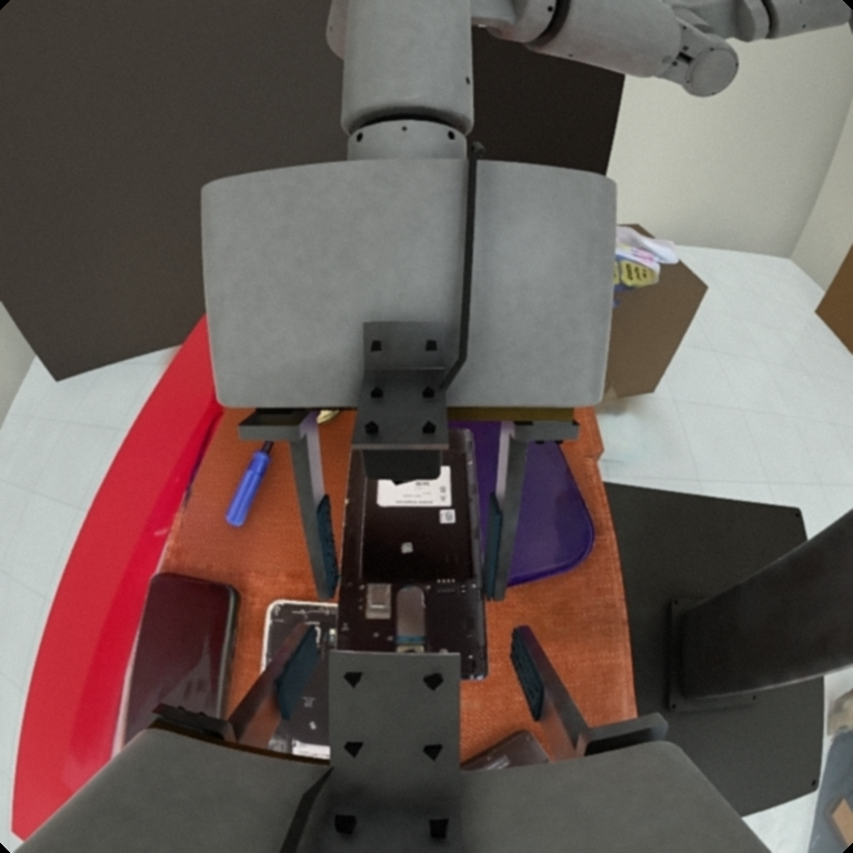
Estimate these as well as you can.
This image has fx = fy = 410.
**distance from fingertips to the blue handled screwdriver near (240, 499)? (Unit: centimetres) Roughly is fine. Reply in plain English.**
Straight-line range from the fingertips to the blue handled screwdriver near (240, 499): 19 cm.

**Does the direction the gripper faces take it within 0.9 cm of the spot at pixel (404, 593)? Reply YES or NO.**
NO

**Where is the spot at pixel (358, 549) relative to my fingertips, in my own frame? (Unit: centimetres) Roughly is fine. Answer in a sentence.**
The three-part move needed to put the fingertips on the spot at pixel (358, 549) is 3 cm to the left, 4 cm up and 4 cm forward.

**How far apart are the jaw tips and the spot at pixel (801, 613)? (Unit: centimetres) Roughly is fine. Answer in a sentence.**
From the fingertips, the distance to the spot at pixel (801, 613) comes to 39 cm.

**How far should the end effector advance along its axis to be level with the spot at pixel (404, 593)? (Unit: centimetres) Roughly is fine. Answer in a sentence.**
The gripper's remaining advance to be level with the spot at pixel (404, 593) is 2 cm.

